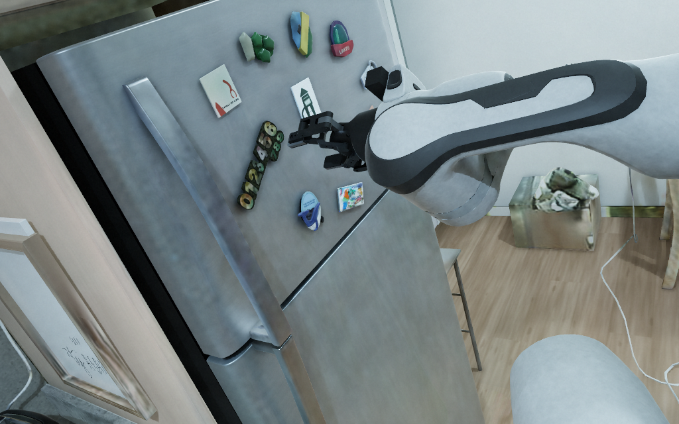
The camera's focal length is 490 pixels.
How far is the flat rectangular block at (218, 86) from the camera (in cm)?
72.3
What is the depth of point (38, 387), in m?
1.238
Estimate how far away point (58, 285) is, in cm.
76.3
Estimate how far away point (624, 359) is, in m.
1.938
